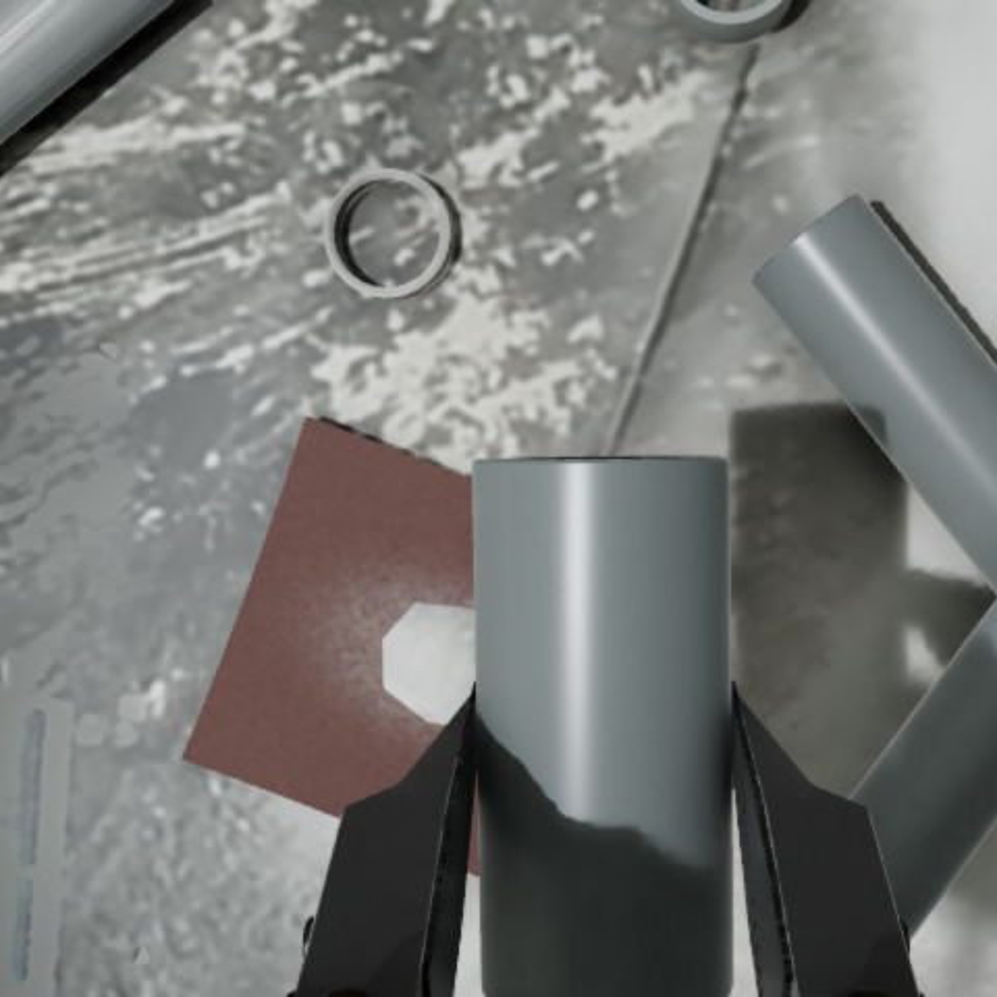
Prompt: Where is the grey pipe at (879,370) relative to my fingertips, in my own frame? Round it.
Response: Right 0.05 m / up 0.01 m / forward 0.08 m.

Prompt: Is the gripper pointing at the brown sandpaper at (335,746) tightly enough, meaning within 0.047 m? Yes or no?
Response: No.

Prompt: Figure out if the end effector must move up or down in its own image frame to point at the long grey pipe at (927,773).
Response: Down.

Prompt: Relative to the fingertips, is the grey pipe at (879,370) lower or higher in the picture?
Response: Higher.

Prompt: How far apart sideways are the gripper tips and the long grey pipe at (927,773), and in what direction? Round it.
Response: Right 0.05 m.

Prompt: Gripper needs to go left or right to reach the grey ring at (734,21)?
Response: Right.

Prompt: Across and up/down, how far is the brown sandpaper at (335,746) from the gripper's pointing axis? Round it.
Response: Left 0.06 m / down 0.07 m.

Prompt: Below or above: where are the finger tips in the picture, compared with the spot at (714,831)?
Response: Above.

